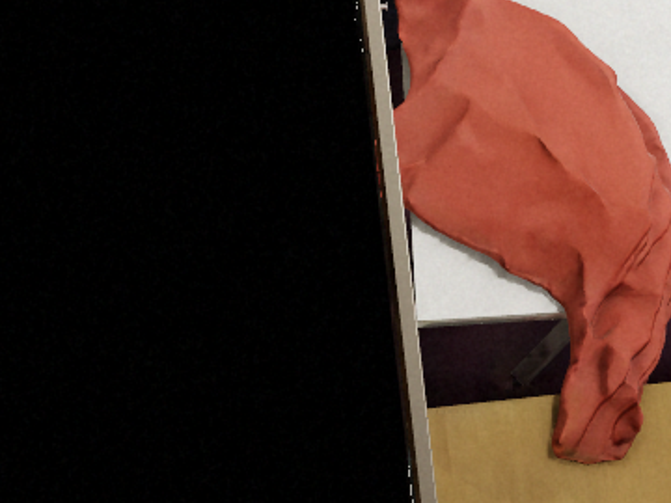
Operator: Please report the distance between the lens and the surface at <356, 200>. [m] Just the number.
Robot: 4.94
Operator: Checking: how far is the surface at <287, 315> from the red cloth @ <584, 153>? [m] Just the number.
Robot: 0.89
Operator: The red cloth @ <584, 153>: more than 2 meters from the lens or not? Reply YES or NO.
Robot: YES
